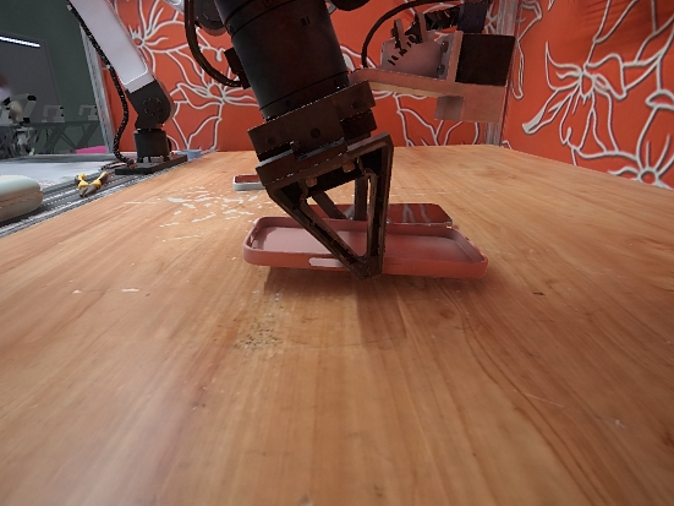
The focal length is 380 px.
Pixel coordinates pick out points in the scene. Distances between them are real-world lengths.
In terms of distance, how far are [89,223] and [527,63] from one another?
946 mm

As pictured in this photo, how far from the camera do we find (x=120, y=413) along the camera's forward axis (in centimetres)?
14.0

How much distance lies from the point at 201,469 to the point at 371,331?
3.96 inches

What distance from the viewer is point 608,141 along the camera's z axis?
2.120 feet

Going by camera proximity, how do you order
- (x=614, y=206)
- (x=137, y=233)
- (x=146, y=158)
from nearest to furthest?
(x=137, y=233)
(x=614, y=206)
(x=146, y=158)

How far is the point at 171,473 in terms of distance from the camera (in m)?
0.117

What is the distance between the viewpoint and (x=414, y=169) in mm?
658

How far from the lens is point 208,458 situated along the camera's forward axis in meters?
0.123

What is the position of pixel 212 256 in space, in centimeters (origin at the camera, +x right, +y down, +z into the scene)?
(-9.8, 0.3, 29.0)

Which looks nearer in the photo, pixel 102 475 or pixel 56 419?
pixel 102 475

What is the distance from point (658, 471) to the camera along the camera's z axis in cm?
12.5

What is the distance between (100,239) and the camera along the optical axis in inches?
12.98

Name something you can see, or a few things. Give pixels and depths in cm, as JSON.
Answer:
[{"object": "pink phone case", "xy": [450, 248], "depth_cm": 28.2}]

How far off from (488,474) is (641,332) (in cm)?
12.7

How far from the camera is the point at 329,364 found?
17.0 cm

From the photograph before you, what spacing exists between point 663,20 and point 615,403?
62.6cm

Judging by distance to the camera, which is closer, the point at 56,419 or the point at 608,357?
the point at 56,419

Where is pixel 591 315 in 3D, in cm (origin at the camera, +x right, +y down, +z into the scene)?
(13.0, 3.2, 21.2)
